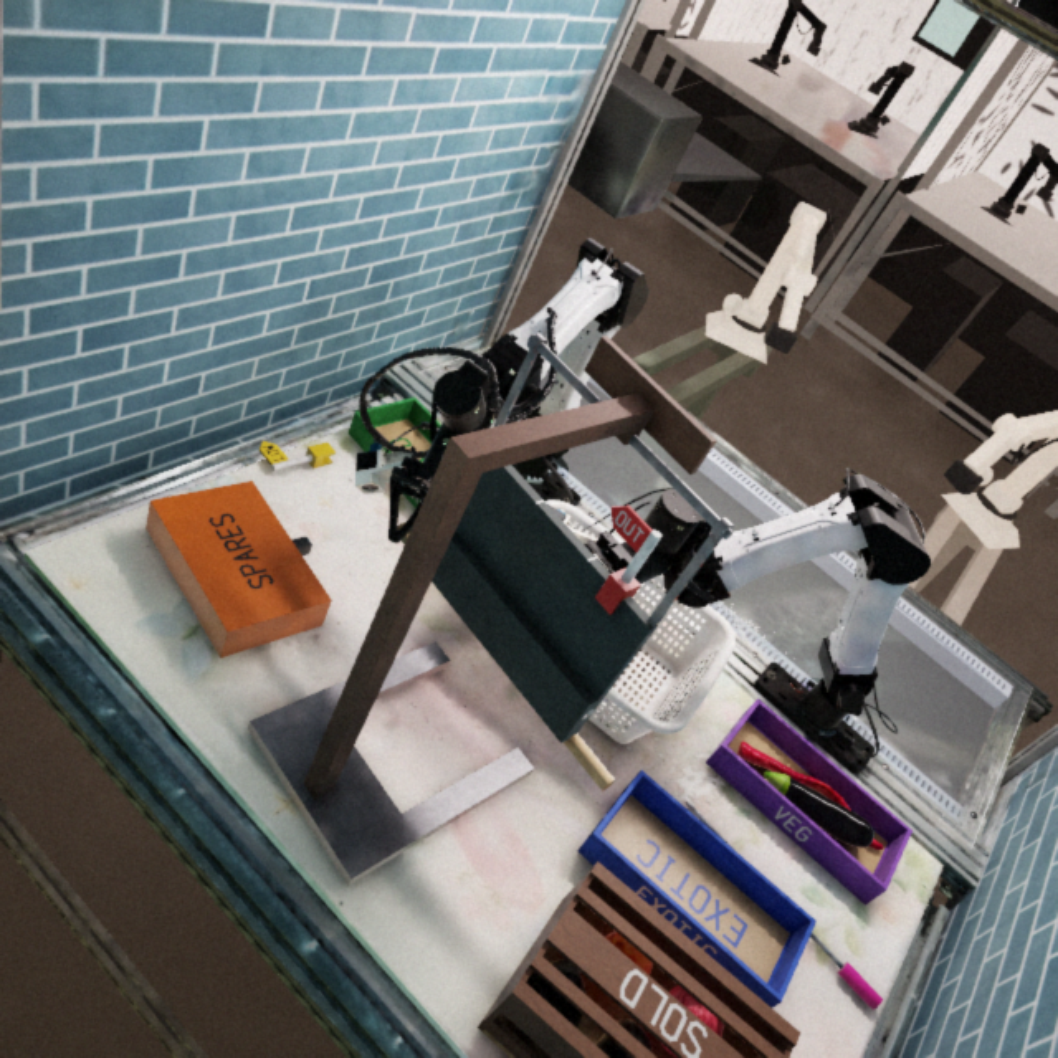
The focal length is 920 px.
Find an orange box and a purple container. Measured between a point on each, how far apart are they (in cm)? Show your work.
Orange box: pixel (230, 557), depth ≈ 114.9 cm
Purple container: pixel (759, 733), depth ≈ 135.1 cm
Gap in the image plane ≈ 75.6 cm
Depth gap = 135.1 - 114.9 = 20.2 cm
Distance = √(gap in the image plane² + depth gap²) = √(75.6² + 20.2²) = 78.3 cm
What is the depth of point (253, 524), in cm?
120.2
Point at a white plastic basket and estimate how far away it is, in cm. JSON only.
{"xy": [688, 660], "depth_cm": 136.3}
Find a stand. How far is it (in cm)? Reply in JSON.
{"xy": [544, 600], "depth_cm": 98.0}
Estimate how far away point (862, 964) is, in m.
1.15
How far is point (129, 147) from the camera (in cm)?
93.8
